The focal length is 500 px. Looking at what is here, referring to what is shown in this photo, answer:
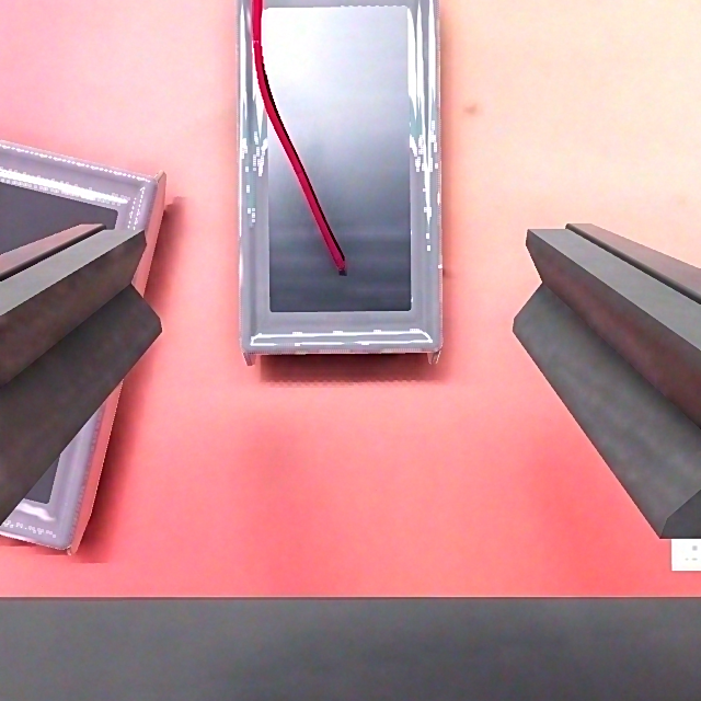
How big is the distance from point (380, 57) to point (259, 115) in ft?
0.126

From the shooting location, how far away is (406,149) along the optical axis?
0.144 metres

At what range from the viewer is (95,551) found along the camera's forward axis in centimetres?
16.0

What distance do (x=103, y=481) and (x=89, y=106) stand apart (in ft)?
0.390

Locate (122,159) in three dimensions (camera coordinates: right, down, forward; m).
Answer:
(-0.072, -0.060, 0.159)

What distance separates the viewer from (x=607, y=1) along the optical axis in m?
0.158

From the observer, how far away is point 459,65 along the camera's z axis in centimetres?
15.8

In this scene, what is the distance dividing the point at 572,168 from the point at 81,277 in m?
0.146

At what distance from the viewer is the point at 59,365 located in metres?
0.073

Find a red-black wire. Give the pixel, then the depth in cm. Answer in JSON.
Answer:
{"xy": [325, 229], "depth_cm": 13.5}

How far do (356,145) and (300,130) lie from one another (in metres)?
0.017

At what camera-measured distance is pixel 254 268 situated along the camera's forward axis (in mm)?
145

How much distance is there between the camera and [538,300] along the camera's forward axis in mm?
97

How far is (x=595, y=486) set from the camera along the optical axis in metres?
0.159

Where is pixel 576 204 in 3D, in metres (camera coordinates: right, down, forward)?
(0.071, -0.046, 0.158)
